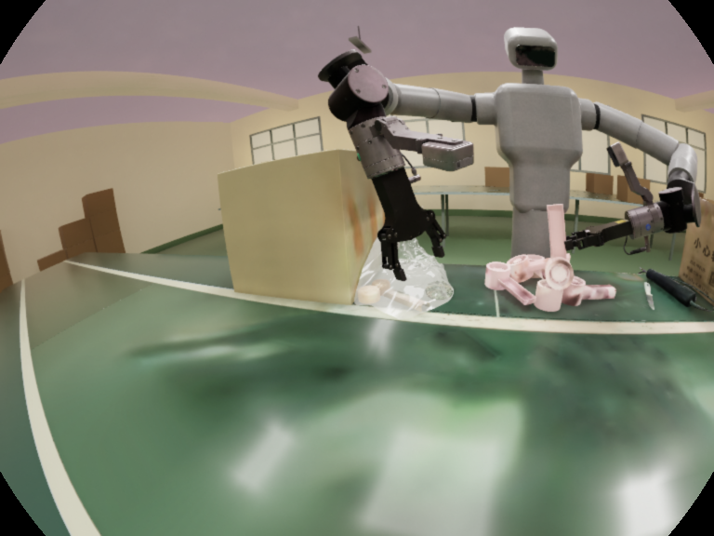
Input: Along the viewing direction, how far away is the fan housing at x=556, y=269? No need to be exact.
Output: About 47 cm.
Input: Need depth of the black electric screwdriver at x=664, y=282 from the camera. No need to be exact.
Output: About 43 cm.
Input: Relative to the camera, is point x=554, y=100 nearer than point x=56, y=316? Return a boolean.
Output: True
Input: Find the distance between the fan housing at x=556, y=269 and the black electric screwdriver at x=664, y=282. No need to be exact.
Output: About 43 cm.
